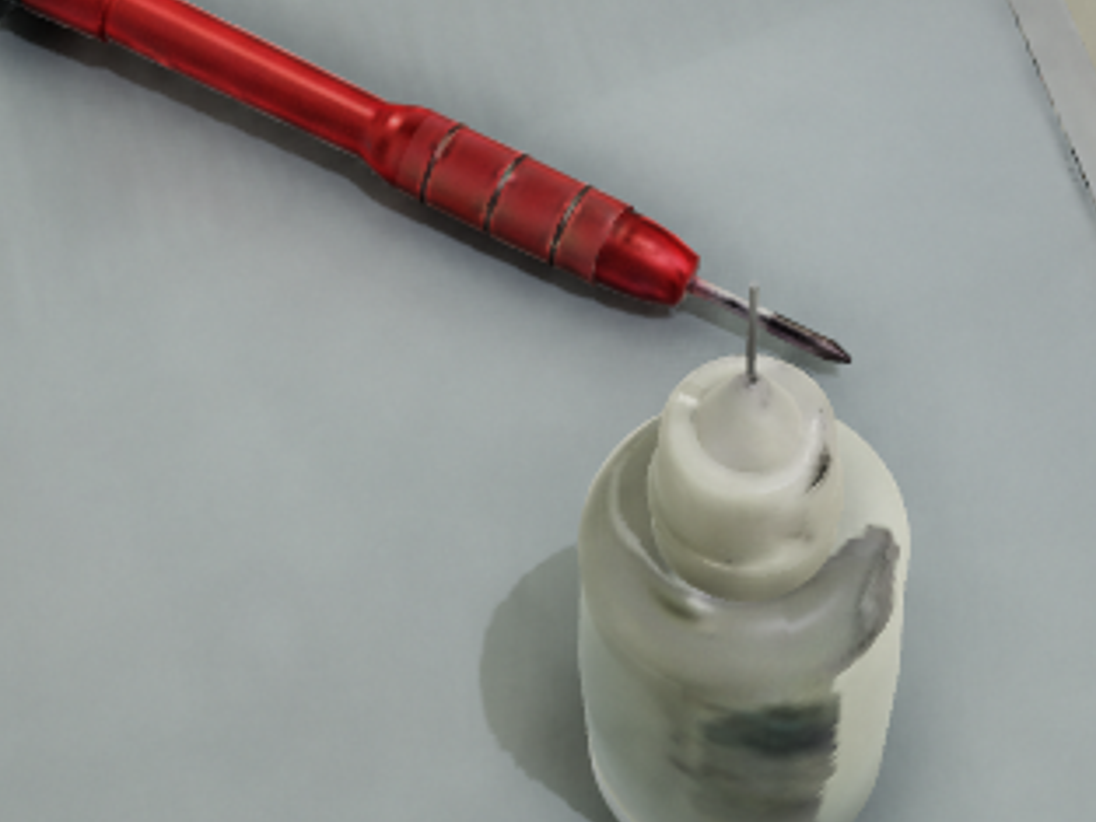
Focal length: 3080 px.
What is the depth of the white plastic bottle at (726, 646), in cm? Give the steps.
Physical size ≈ 3.0 cm
Edge pixels: (578, 640), (899, 653)
Size in the image = √((899 - 578)² + (653 - 640)²) = 321 px
Distance = focal length × physical size / size in the image = 3080 × 3.0 / 321 = 28.8 cm
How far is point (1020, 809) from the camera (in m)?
0.319
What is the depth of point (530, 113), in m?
0.362
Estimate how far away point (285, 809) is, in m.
0.315
